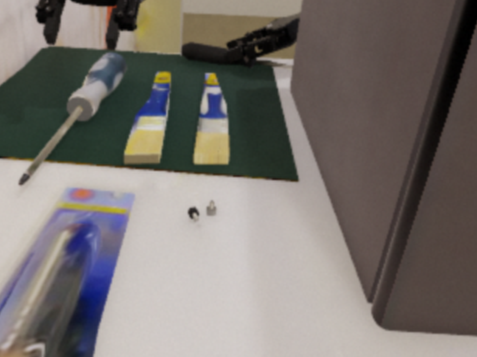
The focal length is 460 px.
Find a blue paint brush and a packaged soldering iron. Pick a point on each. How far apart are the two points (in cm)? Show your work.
Blue paint brush: pixel (140, 145), depth: about 39.0 cm
Packaged soldering iron: pixel (56, 272), depth: about 24.6 cm
Difference in the image plane: about 6.7 cm
Depth difference = 39.0 - 24.6 = 14.4 cm
Distance = sqrt(difference in the image plane^2 + depth difference^2) = sqrt(6.7^2 + 14.4^2) = 15.9 cm
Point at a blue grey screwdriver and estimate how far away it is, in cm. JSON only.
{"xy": [114, 65], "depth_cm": 49.9}
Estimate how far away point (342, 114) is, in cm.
33.0
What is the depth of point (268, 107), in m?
0.491
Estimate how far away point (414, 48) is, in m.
0.221
